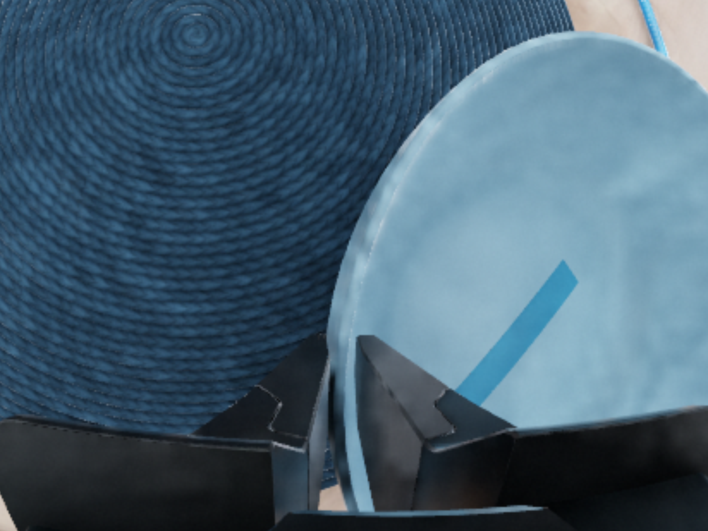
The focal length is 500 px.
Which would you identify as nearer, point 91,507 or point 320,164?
point 91,507

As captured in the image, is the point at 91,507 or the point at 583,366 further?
the point at 583,366

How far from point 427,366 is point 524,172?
0.077m

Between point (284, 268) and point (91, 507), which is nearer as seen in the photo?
point (91, 507)

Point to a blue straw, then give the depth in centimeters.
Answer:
[648,12], 24.3 centimeters

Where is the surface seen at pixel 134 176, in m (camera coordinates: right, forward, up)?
(-0.080, 0.168, 0.033)

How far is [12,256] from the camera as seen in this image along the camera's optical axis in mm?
155

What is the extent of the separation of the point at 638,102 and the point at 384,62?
0.337ft

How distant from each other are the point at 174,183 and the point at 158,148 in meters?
0.015

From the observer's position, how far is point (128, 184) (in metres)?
0.168

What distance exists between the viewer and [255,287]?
182 mm

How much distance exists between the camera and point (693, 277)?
16.9cm

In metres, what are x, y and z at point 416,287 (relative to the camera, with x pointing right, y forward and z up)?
(0.021, 0.163, -0.007)

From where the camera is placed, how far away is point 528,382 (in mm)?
178

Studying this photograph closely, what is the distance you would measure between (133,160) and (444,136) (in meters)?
0.111

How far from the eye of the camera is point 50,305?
160mm

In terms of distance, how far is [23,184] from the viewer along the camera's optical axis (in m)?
0.156

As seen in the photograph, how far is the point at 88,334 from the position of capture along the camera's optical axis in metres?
0.164
